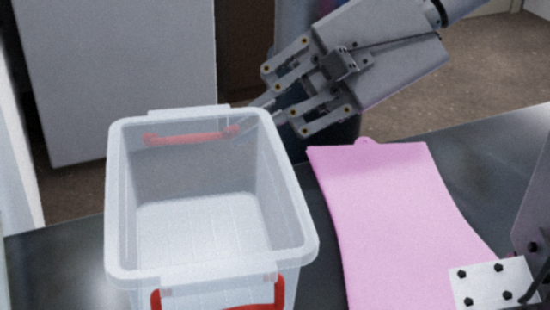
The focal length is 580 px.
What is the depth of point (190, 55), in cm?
189.2
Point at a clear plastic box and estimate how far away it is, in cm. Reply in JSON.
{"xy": [180, 176], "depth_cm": 53.9}
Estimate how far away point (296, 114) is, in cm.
53.6
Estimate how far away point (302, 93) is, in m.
0.84
